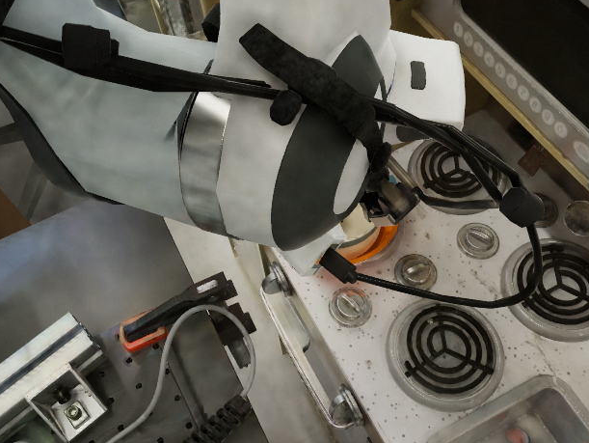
Input: Compute the depth of the stove knob near (x=349, y=304) in camera coordinates. (Unit: centimetres)
Output: Its depth is about 68.7 cm.
Input: How far off is the hob knob near (x=411, y=269) from whoever took this picture? (Unit: centimetres)
Output: Maybe 70.4 cm.
Input: Estimate the camera's range to pixel (x=47, y=6). (Unit: centimetres)
Output: It's roughly 23.6 cm from the lens.
Input: how far between the stove knob near (x=349, y=304) and the hob knob near (x=411, y=269)
(Unit: centimetres)
Output: That's roughly 8.9 cm.
Input: Estimate the distance from the camera to pixel (x=202, y=250). (Unit: centimetres)
Output: 141.4 cm, roughly.
